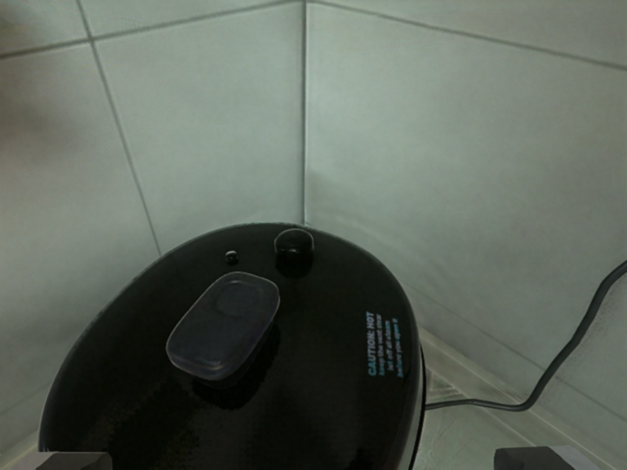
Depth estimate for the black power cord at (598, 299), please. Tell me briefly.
Roughly 303 millimeters from the viewpoint.
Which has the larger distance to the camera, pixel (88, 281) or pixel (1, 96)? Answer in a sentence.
I think pixel (88, 281).
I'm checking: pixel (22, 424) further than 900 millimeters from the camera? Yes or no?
no
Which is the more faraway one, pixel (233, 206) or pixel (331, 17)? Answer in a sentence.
Pixel (233, 206) is further away.
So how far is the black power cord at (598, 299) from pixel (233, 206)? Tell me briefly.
Around 375 millimeters.
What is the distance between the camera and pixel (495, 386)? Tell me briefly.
About 479 millimeters from the camera.
